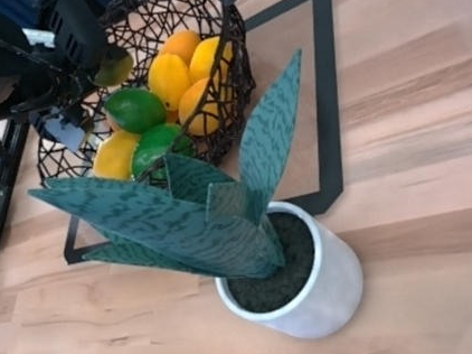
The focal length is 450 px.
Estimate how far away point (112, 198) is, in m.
0.19
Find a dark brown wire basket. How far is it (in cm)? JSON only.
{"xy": [227, 37], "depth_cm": 41.5}
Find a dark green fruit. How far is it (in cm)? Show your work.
Location: (130, 118)
Edge pixels: (113, 120), (160, 97)
Size in the image = √((160 - 113)² + (120 - 97)²) = 52 px
Real size ≈ 5.9 cm
Distance = focal length · real size / size in the image = 450 · 5.9 / 52 = 51.1 cm
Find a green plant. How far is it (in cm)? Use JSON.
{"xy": [282, 248], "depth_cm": 34.0}
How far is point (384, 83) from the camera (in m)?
0.42
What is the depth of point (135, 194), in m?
0.19
